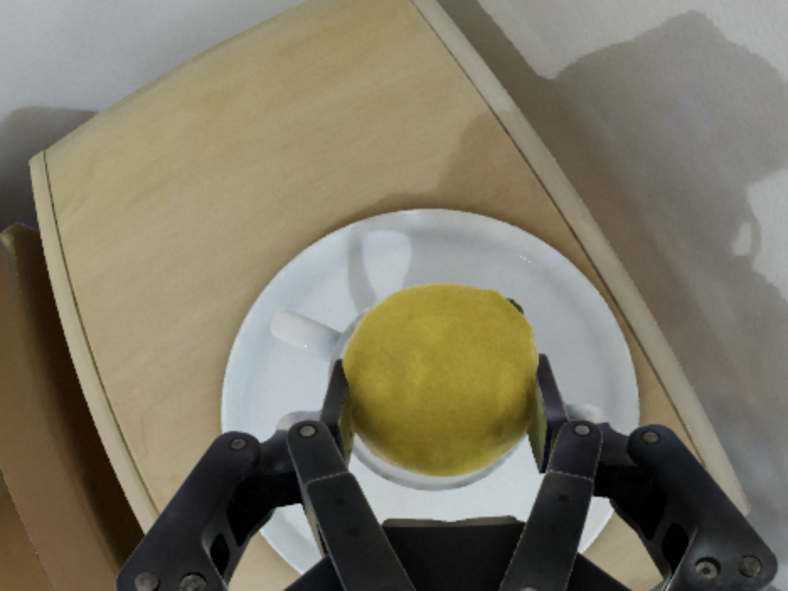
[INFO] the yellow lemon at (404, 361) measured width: 0.06 metres.
